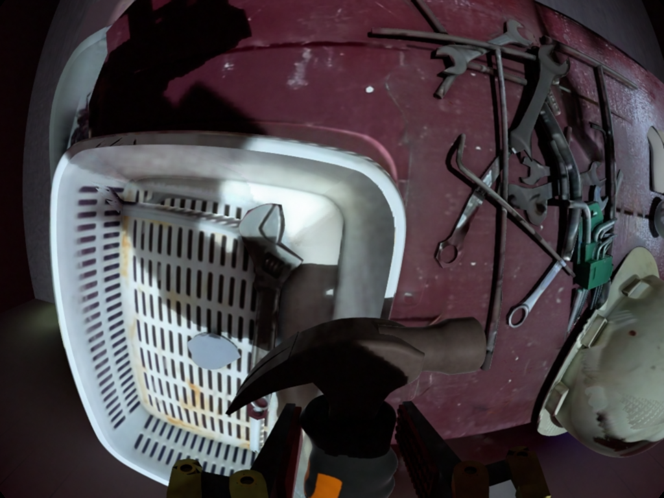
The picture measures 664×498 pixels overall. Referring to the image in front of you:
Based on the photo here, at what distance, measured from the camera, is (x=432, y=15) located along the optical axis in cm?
17.9

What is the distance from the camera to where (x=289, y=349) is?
0.346ft

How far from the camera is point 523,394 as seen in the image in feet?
0.827

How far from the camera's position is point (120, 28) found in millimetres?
188

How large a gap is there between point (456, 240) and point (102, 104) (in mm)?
381

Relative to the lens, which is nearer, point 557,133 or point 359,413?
point 359,413

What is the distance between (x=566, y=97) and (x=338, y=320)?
1.031ft

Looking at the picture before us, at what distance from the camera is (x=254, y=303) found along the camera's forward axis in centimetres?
23.1

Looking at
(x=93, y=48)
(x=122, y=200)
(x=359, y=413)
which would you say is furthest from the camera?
(x=93, y=48)

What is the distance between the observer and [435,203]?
0.218 m

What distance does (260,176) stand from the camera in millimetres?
186

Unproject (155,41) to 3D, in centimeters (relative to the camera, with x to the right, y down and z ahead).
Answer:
(-18.0, -21.2, 19.4)

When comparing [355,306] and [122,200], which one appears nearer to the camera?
[355,306]

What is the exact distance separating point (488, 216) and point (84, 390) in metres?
0.402

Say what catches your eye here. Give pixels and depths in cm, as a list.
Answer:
- adjustable wrench (271,276): 21.6 cm
- grey open-end wrench (456,58): 18.4 cm
- silver combination wrench (467,214): 21.4 cm

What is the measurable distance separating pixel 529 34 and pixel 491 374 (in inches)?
14.25

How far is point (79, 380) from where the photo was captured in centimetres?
16.5

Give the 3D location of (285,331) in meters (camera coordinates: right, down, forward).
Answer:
(-0.040, 0.071, 0.235)
